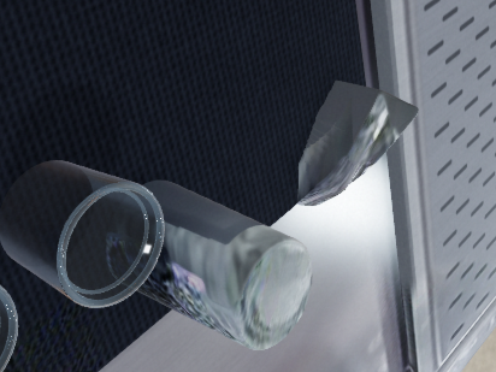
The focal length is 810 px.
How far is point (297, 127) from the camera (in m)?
0.798
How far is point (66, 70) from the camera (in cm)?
57.7
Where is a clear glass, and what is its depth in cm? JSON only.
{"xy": [112, 249], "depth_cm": 54.1}
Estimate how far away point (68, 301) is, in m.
0.621
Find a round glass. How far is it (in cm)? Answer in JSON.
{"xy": [237, 273], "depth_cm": 55.6}
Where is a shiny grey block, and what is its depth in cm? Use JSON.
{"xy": [347, 112], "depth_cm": 79.7}
